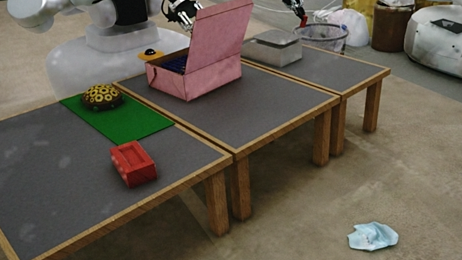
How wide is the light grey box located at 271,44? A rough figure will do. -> Approximately 8 inches
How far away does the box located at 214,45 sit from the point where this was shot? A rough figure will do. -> Approximately 46 inches
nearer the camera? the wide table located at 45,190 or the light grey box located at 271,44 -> The wide table
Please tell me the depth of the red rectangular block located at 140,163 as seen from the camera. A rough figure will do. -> Approximately 34 inches
